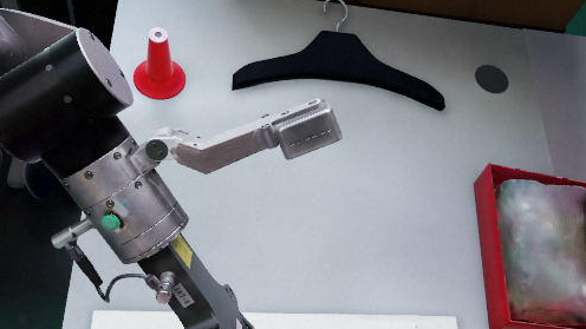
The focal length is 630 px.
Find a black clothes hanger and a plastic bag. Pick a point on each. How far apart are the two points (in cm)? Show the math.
Black clothes hanger: at (336, 58), depth ≈ 88.7 cm
Plastic bag: at (551, 248), depth ≈ 74.5 cm
Offset in the image plane ≈ 36.0 cm
Depth offset = 88.7 − 74.5 = 14.2 cm
Straight-line distance = √(offset in the image plane² + depth offset²) = √(36.0² + 14.2²) = 38.7 cm
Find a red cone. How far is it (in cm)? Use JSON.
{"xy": [157, 76], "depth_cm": 79.8}
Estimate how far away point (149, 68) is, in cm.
79.3
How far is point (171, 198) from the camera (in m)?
0.441
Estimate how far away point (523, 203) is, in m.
0.764
